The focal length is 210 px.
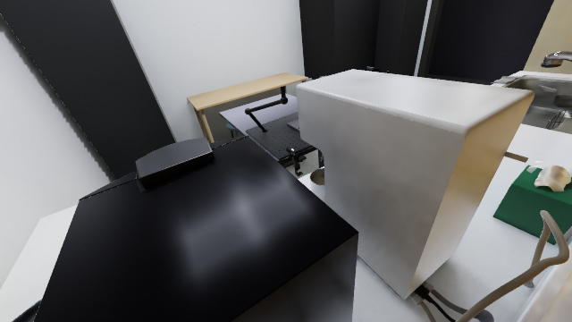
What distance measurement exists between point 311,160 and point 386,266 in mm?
2035

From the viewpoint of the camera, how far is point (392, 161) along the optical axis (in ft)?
1.052

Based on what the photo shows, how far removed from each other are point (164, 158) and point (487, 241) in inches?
29.16

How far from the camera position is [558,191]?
475 millimetres

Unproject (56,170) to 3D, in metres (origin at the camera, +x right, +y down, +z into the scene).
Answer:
(-1.412, 0.058, 1.321)

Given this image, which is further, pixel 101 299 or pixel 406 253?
pixel 406 253

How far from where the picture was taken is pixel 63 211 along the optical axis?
1049 mm

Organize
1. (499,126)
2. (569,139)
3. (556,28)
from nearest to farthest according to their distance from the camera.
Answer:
(499,126)
(569,139)
(556,28)

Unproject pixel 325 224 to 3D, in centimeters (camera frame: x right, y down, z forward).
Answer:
(4.3, 6.8, 23.1)

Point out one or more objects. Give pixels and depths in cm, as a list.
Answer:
- faucet [556, 59]: 93.1 cm

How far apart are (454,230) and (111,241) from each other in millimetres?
526

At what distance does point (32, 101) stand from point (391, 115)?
210.7cm

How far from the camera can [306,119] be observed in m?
0.484

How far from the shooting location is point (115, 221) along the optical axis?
275mm

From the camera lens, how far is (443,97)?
1.005 ft

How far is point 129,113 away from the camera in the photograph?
73.22 inches

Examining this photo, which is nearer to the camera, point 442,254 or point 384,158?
point 384,158

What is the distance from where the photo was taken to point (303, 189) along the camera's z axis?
282 mm
